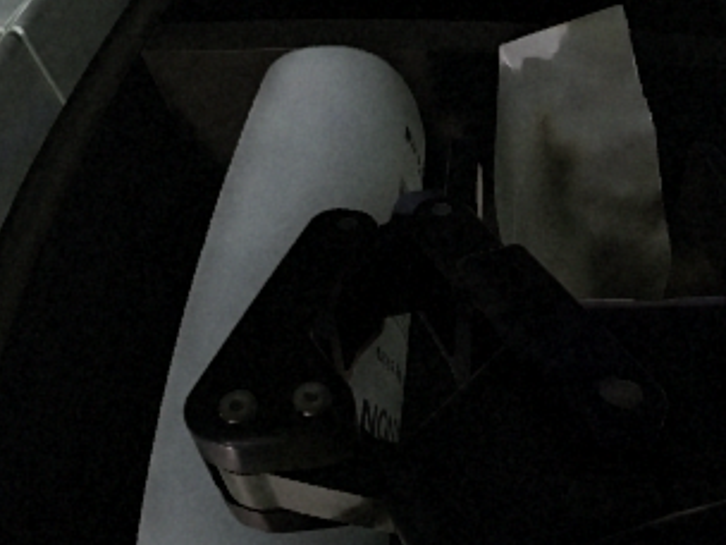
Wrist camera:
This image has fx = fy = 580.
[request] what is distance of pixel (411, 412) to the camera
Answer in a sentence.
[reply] The camera is separated from pixel (411, 412) by 326 mm.
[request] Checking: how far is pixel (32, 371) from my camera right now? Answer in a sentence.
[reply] The estimated depth of pixel (32, 371) from the camera is 167 mm.
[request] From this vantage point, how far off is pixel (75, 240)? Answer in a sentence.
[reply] The camera depth at pixel (75, 240) is 186 mm.
